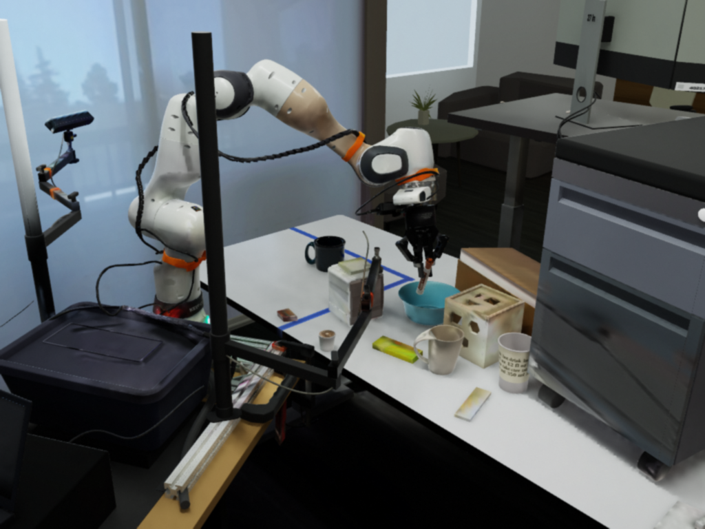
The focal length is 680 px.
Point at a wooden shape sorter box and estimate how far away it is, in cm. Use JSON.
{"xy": [474, 324], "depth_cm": 184.8}
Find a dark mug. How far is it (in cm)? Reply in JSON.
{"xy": [332, 251], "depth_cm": 219.9}
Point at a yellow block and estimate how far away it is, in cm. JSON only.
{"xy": [383, 347], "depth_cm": 176.6}
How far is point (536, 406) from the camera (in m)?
1.56
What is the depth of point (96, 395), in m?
1.31
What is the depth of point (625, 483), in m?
1.32
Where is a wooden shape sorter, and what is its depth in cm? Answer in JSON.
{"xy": [485, 295], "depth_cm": 176.6}
